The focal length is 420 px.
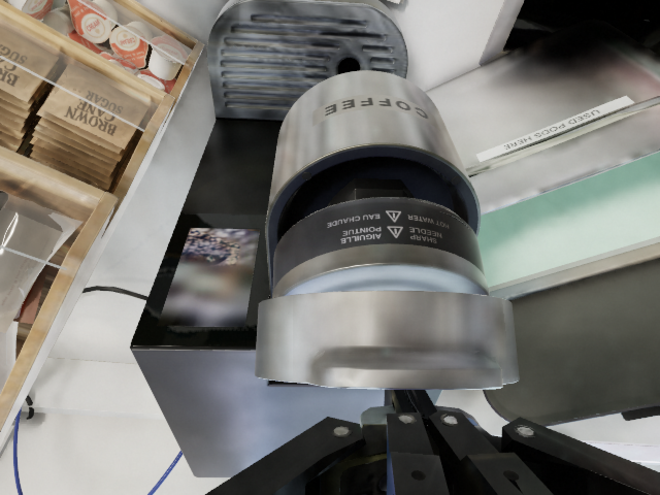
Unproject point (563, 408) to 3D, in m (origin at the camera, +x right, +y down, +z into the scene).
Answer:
(0.190, 0.131, 0.340)

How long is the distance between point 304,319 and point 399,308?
0.04 metres

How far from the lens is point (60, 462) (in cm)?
72.7

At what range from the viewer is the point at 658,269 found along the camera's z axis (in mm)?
354

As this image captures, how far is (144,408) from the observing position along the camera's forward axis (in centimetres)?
79.6

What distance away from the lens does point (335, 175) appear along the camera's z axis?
0.22m

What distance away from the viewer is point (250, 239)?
1.039ft

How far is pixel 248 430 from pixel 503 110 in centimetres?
35.6

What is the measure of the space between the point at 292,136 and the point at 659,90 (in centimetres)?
28.7

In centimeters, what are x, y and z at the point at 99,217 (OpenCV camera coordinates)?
(-12.5, -1.7, 22.7)

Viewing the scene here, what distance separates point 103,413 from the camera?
78.5 cm

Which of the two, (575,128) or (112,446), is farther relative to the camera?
(112,446)

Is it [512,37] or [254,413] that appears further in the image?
[512,37]

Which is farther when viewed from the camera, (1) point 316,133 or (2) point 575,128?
(2) point 575,128

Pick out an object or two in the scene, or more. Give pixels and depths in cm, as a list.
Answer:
- sugar packet [99,149]: 32.0 cm

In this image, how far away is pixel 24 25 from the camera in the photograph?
29.5 cm

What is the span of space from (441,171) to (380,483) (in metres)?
0.14

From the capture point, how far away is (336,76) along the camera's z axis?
259mm
